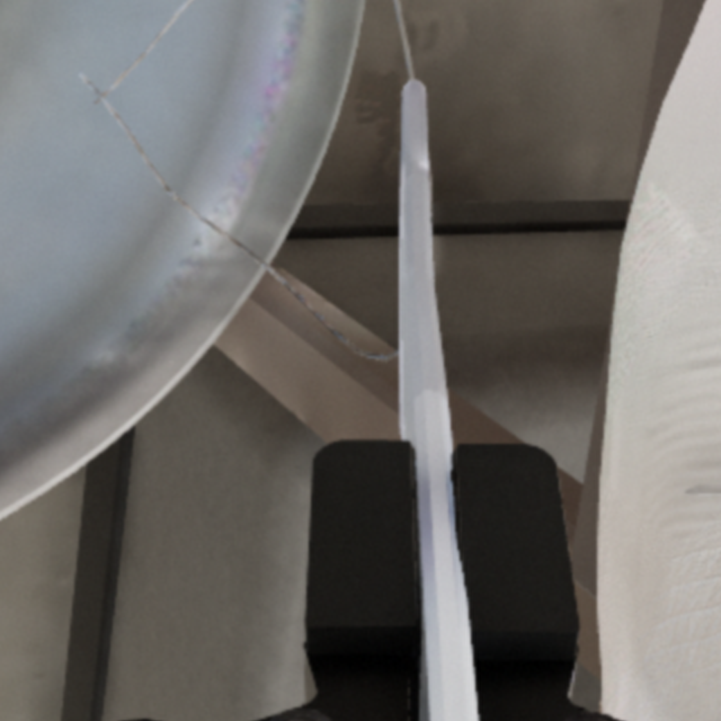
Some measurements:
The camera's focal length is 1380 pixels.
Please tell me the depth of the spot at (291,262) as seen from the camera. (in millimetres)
Close to 713 millimetres.
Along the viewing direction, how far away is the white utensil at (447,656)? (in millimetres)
That's 88 millimetres.
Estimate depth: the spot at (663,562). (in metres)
Roughly 0.265 metres from the viewpoint.
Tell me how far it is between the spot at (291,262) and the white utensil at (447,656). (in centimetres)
Estimated: 63.0 centimetres.
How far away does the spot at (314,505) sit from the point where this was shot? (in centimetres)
Roughly 10.2 centimetres from the viewpoint.
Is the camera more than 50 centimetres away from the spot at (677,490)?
No
